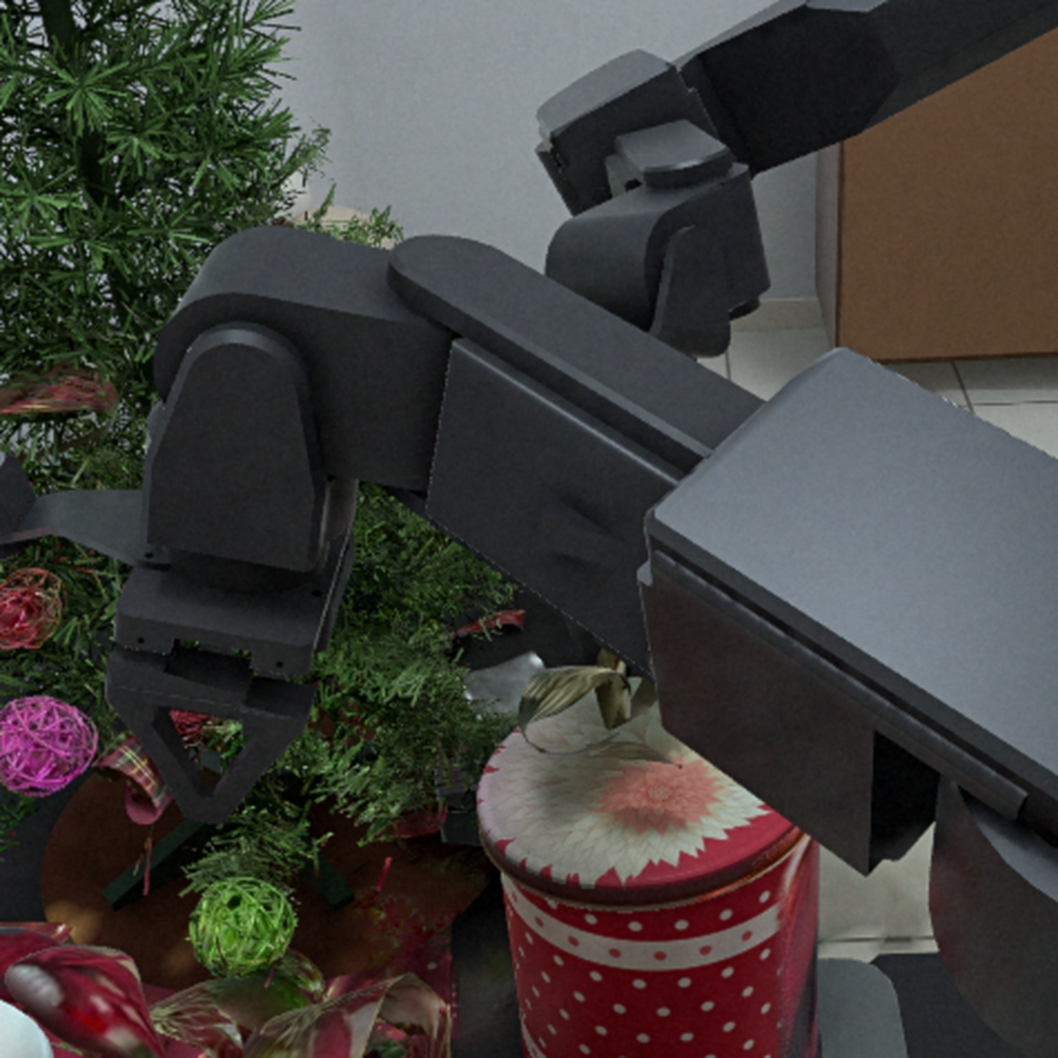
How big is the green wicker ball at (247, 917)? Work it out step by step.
Actual size ≈ 4.8 cm
Opposite edges: (207, 966), (273, 887)
Size in the image = √((273 − 207)² + (966 − 887)²) = 103 px
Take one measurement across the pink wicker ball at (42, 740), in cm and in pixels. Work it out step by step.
Actual size ≈ 4.6 cm
Opposite edges: (22, 792), (59, 699)
Size in the image = √((59 − 22)² + (792 − 699)²) = 100 px
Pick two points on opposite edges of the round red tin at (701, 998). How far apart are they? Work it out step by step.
Actual size ≈ 14.6 cm
Opposite edges: (521, 1021), (816, 984)
Size in the image = √((816 − 521)² + (1021 − 984)²) = 297 px
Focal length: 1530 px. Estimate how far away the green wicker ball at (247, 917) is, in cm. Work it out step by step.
Depth = focal length × actual size ÷ size in the image = 1530 × 4.8 ÷ 103 = 71.3 cm
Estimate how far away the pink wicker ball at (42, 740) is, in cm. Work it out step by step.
Depth = focal length × actual size ÷ size in the image = 1530 × 4.6 ÷ 100 = 70.4 cm
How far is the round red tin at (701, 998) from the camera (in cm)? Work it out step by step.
Depth = focal length × actual size ÷ size in the image = 1530 × 14.6 ÷ 297 = 75.2 cm
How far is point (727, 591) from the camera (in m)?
0.364
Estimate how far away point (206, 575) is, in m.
0.514
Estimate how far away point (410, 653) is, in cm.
78.6
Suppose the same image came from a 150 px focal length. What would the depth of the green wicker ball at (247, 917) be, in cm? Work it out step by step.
Depth = focal length × actual size ÷ size in the image = 150 × 4.8 ÷ 103 = 7.0 cm
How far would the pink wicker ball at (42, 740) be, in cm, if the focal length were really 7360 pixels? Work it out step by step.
Depth = focal length × actual size ÷ size in the image = 7360 × 4.6 ÷ 100 = 338.6 cm
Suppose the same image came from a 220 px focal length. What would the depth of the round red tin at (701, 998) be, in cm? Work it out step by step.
Depth = focal length × actual size ÷ size in the image = 220 × 14.6 ÷ 297 = 10.8 cm
